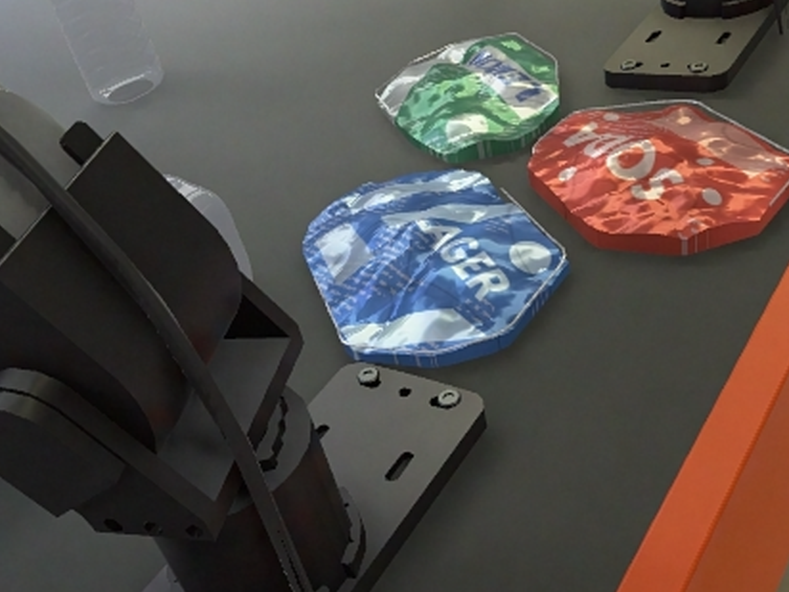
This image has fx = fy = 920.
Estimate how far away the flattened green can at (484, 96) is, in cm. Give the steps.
Physical span: about 10.4 cm
Edges: (387, 116), (558, 82)
Span in the image = sqrt((558 - 387)^2 + (116 - 82)^2) = 174 px
Depth = focal length * physical span / span in the image = 920 * 10.4 / 174 = 55.0 cm
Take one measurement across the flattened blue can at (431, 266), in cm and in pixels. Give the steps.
Physical span: about 10.9 cm
Edges: (329, 312), (535, 221)
Span in the image = sqrt((535 - 329)^2 + (312 - 221)^2) = 225 px
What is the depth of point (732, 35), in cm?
51.9
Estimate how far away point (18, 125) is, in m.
0.23
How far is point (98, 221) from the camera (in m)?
0.24
